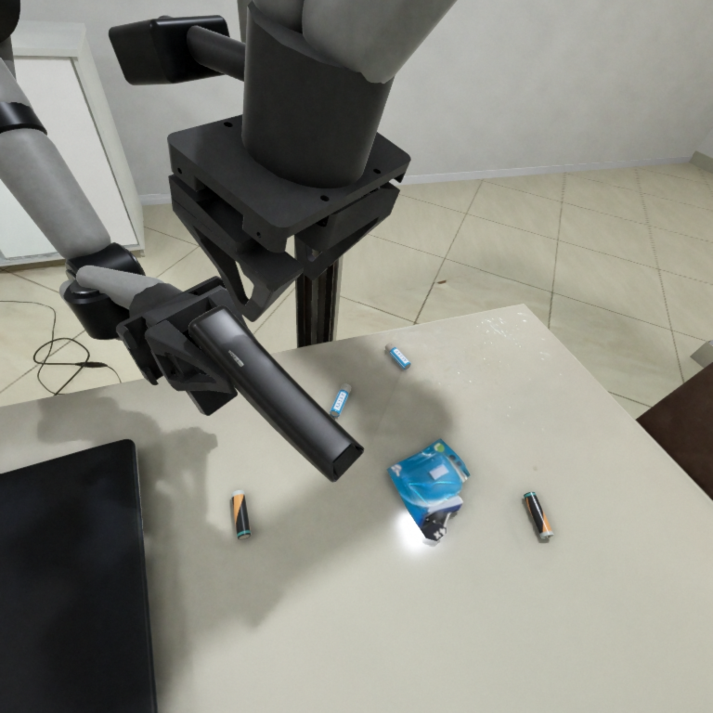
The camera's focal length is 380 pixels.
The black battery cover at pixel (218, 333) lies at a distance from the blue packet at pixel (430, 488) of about 30 cm.
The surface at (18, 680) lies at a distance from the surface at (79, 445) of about 22 cm.
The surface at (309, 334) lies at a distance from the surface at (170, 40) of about 88 cm.
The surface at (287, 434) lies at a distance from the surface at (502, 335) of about 49 cm.
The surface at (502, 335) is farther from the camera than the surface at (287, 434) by 38 cm.
